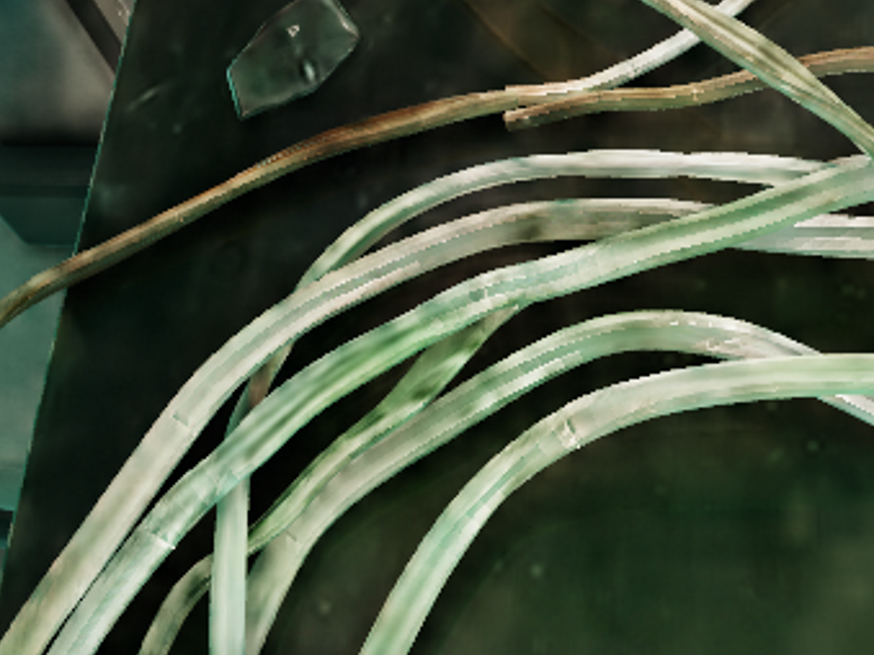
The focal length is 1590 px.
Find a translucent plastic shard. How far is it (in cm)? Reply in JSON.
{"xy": [315, 21], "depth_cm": 38.4}
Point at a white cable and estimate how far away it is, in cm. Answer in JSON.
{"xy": [715, 225], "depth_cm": 32.2}
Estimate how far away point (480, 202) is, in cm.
35.9
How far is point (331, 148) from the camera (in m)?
0.362
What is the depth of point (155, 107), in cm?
38.6
